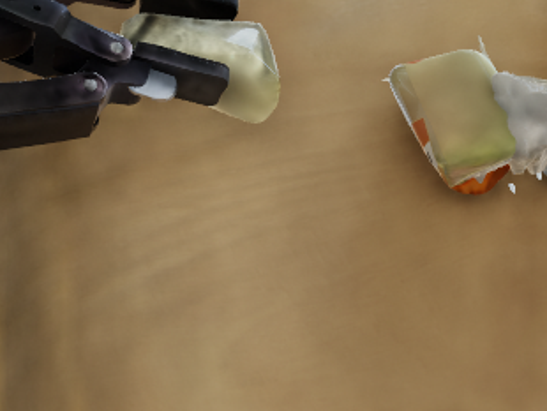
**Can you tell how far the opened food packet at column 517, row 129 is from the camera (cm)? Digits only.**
28.9

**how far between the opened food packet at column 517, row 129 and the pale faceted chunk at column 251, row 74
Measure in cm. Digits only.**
11.1

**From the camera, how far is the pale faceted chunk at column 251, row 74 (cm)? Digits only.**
28.6

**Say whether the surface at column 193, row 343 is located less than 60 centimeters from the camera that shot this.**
Yes.

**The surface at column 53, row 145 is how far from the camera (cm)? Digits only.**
32.7

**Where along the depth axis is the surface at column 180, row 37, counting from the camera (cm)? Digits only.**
28.4

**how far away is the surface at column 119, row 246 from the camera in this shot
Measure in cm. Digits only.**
31.1

